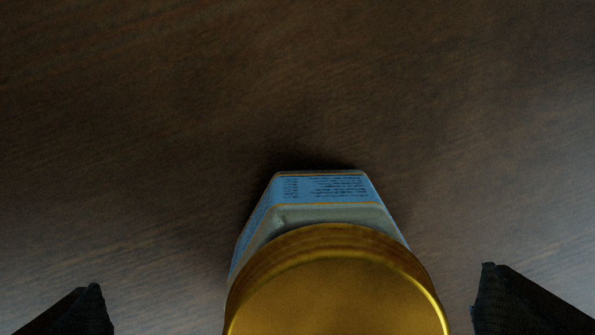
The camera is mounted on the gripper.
Relative to the camera, the spot at pixel (560, 138) sits at a depth of 13 centimetres.
The segment joining the spot at pixel (107, 20) and the spot at pixel (487, 167) has a length of 10 centimetres.
The camera is separated from the spot at pixel (379, 146) by 13 centimetres.
The spot at pixel (487, 167) has a depth from the camera of 13 centimetres.
Going straight from the spot at pixel (128, 227) to the spot at pixel (560, 138) covers 11 centimetres.
The estimated depth of the spot at pixel (411, 74) from the camera is 12 centimetres.
A string stretched from the spot at pixel (123, 201) to the spot at pixel (411, 74) would measure 8 centimetres.
From the lens, the spot at pixel (107, 20) is about 12 centimetres away.
